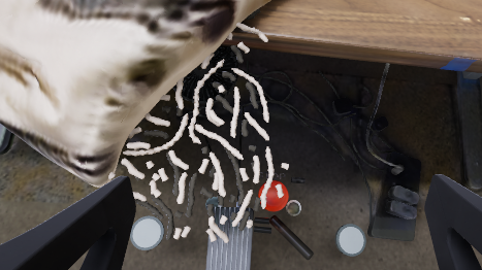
The side-to-side move that centers the gripper on pixel 6,92 is 166 mm left.
Along the gripper's pointing direction, pixel 6,92 lies ahead of the fingertips by 117 mm.
